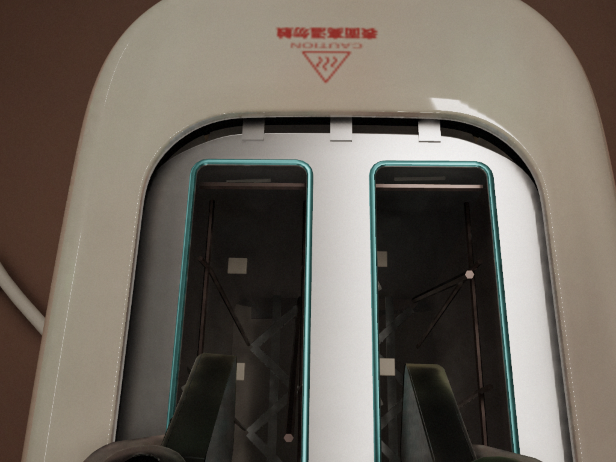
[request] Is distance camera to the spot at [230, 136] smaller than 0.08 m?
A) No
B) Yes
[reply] A) No
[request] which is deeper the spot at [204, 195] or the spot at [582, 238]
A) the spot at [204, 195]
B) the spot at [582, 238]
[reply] A) the spot at [204, 195]
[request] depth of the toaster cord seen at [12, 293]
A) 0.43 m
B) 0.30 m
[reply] B) 0.30 m
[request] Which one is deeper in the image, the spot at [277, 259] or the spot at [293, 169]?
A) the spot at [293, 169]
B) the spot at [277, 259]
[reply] B) the spot at [277, 259]
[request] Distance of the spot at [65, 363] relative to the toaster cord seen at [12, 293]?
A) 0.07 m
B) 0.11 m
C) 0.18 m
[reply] C) 0.18 m
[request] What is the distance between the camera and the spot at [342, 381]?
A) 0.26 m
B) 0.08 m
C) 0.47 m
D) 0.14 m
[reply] D) 0.14 m
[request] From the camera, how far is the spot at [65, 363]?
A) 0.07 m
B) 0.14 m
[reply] B) 0.14 m
